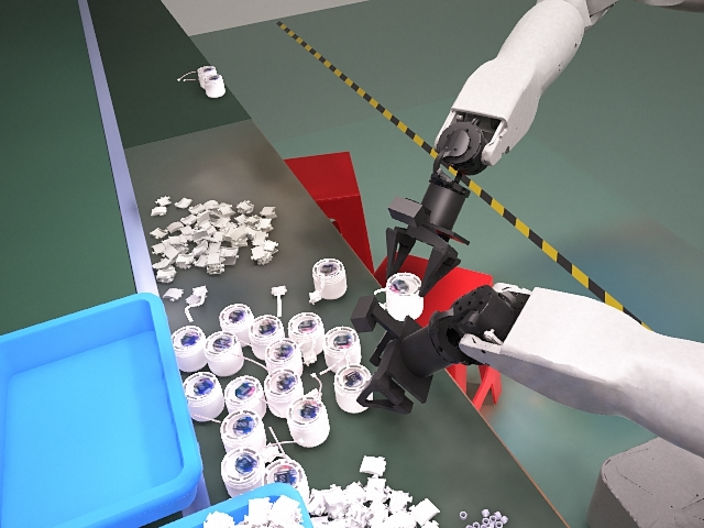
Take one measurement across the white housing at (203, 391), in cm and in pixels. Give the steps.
Actual size ≈ 6.9 cm
Endpoints: (199, 372), (210, 420)
Size in pixels = √((210 − 199)² + (420 − 372)²) = 49 px
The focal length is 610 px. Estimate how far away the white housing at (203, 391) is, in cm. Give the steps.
Depth = focal length × actual size / size in pixels = 610 × 6.9 / 49 = 85.9 cm
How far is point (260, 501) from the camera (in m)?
0.68
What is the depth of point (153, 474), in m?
0.81
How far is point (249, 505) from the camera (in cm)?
67.9
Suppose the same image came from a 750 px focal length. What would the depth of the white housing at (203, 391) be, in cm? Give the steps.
Depth = focal length × actual size / size in pixels = 750 × 6.9 / 49 = 105.6 cm
